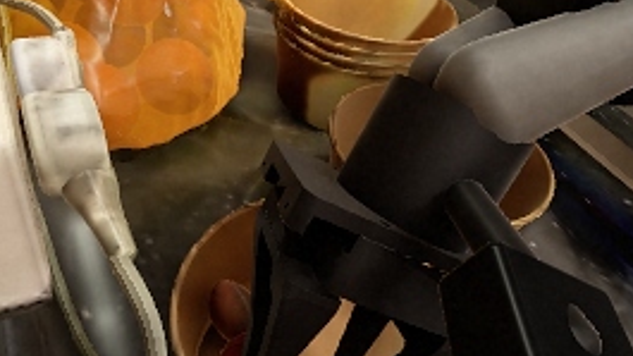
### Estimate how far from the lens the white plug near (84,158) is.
16.7 cm

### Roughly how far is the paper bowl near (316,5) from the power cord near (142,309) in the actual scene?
37.9 cm

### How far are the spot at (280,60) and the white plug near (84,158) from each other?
27.5 cm

